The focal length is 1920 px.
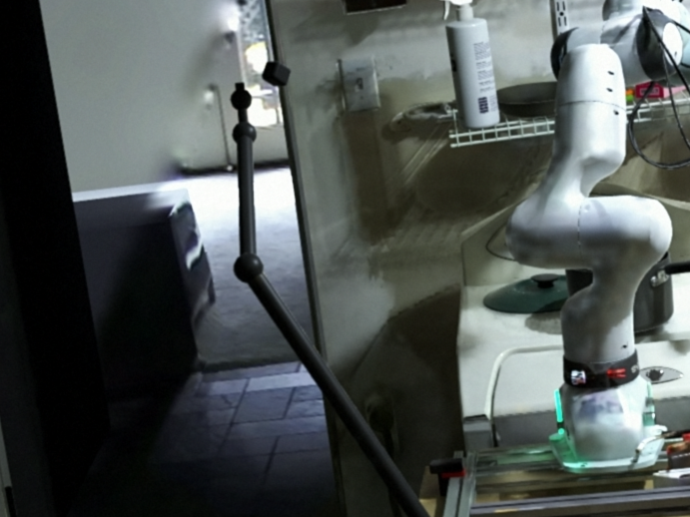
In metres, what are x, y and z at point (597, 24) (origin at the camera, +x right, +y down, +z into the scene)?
(0.405, -0.376, 3.072)

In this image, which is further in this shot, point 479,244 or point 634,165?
point 634,165

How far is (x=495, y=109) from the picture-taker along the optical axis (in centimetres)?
375.3

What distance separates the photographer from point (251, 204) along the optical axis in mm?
2817

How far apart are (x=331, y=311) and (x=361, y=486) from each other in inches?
15.97

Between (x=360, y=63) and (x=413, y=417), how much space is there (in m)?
0.790

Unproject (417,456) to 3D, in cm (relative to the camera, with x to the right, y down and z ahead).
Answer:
(16.1, 43.7, 423.4)

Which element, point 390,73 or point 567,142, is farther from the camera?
point 390,73

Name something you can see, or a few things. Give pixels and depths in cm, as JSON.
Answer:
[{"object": "green pot lid", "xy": [520, 297], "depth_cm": 358.8}, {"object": "white tall bottle", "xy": [467, 53], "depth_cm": 370.7}]

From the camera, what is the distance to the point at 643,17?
302.8 centimetres

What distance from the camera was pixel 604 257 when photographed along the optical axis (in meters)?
2.896

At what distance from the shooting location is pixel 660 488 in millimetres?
2866

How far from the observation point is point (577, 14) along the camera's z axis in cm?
400.0

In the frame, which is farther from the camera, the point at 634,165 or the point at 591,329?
the point at 634,165

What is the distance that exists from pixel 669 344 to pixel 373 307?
990mm

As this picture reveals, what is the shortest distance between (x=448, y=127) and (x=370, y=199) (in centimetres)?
22.7

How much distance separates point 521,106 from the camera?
375.6cm

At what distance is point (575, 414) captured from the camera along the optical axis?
2.924 meters
